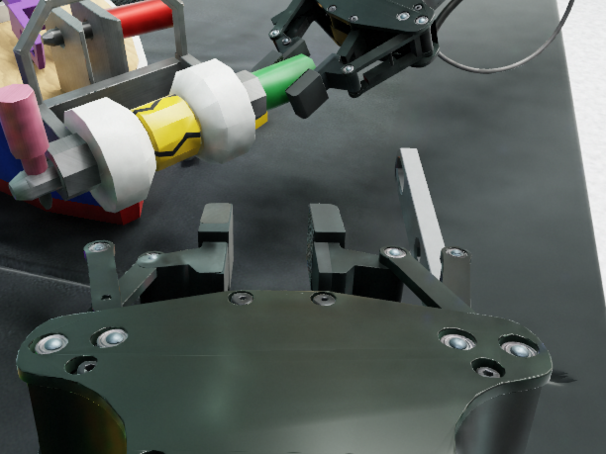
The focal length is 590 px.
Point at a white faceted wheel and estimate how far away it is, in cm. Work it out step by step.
Location: (96, 124)
Endpoints: (95, 101), (134, 203)
Apparent span = sqrt((134 - 95)^2 + (203 - 101)^2) = 109 px
Physical span: about 4.7 cm
Distance = focal length * physical span / apparent span = 590 * 4.7 / 109 = 25.4 cm
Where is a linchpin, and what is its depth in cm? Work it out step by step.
Location: (23, 143)
Endpoints: (9, 85), (39, 173)
Apparent span = sqrt((39 - 9)^2 + (173 - 85)^2) = 93 px
Physical span: about 3.7 cm
Distance = focal length * physical span / apparent span = 590 * 3.7 / 93 = 23.5 cm
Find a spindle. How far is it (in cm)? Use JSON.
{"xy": [278, 77], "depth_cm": 29.8}
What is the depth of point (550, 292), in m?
0.326
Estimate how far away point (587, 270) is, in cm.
33.8
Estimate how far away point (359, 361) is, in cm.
9.8
